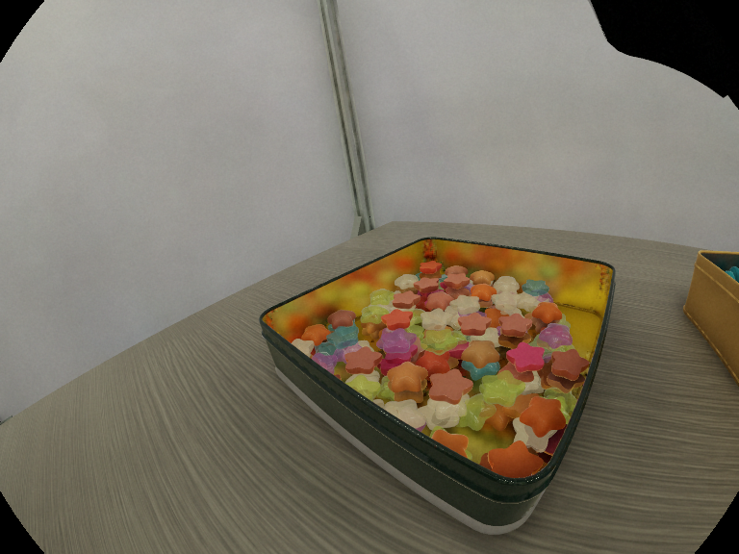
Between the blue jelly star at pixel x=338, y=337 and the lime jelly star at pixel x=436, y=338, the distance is 58 mm.
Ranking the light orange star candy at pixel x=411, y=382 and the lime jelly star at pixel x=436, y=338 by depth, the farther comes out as the lime jelly star.
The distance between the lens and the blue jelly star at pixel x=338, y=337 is 173 mm.
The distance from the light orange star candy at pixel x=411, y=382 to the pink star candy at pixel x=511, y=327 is 66 mm.
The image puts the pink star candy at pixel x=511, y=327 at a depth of 150 mm.
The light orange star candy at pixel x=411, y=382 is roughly 20 mm across.
